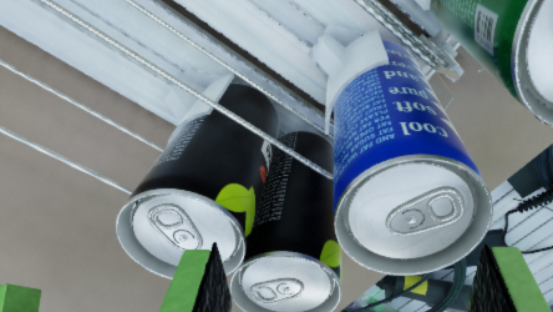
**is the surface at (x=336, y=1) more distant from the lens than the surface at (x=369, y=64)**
yes

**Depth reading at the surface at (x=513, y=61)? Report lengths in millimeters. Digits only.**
81

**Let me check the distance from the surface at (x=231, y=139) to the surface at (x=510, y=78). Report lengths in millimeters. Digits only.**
123

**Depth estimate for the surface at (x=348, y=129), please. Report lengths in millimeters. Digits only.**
138

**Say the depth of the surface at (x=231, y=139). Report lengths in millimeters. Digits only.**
179

